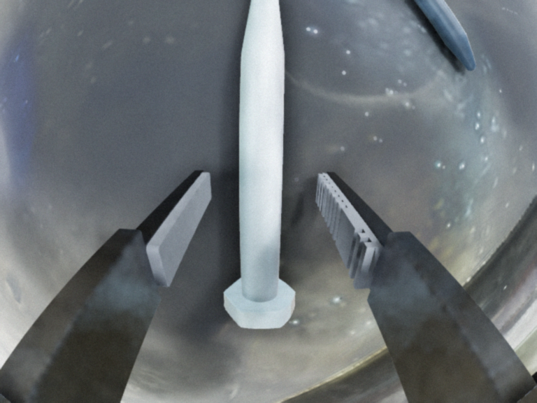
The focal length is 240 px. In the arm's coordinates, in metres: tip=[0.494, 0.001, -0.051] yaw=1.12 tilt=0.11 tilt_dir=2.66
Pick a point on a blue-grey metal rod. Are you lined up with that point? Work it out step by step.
Blue-grey metal rod: pixel (449, 27)
Spot straight below the gripper: (264, 180)
Error right in the image ≈ 0.091 m
Error up in the image ≈ 0.085 m
Image right, in the arm's axes = (cos(yaw), sin(yaw)) = (cos(1.12), sin(1.12)) = (0.436, 0.900)
Image up, in the arm's axes = (-sin(yaw), cos(yaw)) = (-0.900, 0.436)
Move = error right · image right + error up · image up = 0.091 · (0.436, 0.900) + 0.085 · (-0.900, 0.436) = (-0.037, 0.119) m
New position = tip + move = (0.494, 0.001) + (-0.037, 0.119) = (0.457, 0.120) m
Distance to move = √((-0.037)² + 0.119²) = 0.125 m
Lined up (within 0.02 m)? 0.125 ≥ 0.02, so no
